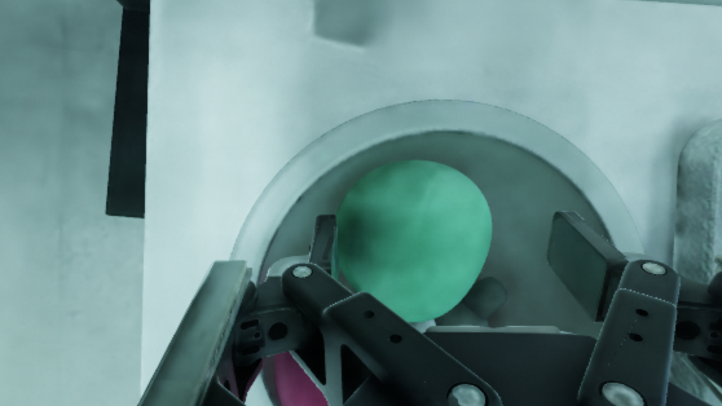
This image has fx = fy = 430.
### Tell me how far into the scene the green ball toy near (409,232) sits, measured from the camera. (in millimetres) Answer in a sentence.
From the viewpoint of this photo, the green ball toy near (409,232) is 149 millimetres away.

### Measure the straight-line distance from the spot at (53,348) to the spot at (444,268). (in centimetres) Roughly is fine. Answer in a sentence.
The distance from the spot at (53,348) to the spot at (444,268) is 64 centimetres.

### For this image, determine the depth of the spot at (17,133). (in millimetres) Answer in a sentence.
The distance between the lens and the spot at (17,133) is 555 millimetres.

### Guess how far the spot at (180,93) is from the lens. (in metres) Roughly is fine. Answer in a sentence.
Relative to the camera, the spot at (180,93) sits at a depth of 0.15 metres.

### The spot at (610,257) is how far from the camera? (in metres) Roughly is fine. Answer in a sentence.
The spot at (610,257) is at a depth of 0.13 metres.

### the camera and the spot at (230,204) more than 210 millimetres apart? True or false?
False

